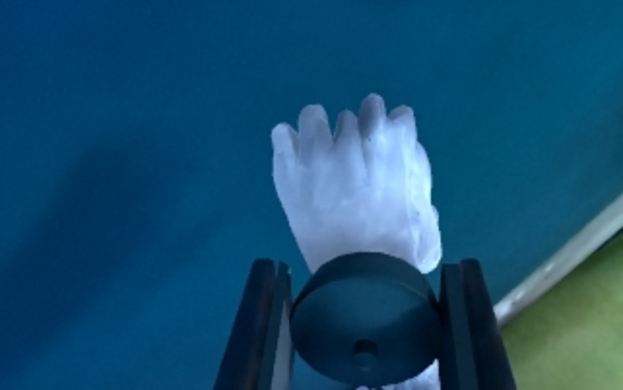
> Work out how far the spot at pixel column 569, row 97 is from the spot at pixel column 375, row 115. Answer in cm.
Looks like 14.5cm.
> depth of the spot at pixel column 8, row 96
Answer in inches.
Approximately 5.9in.
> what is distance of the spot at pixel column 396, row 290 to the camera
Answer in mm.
I'd say 115mm.
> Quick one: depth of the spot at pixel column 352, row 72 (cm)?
18.8cm or so.
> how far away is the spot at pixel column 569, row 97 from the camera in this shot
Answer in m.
Close to 0.246m.
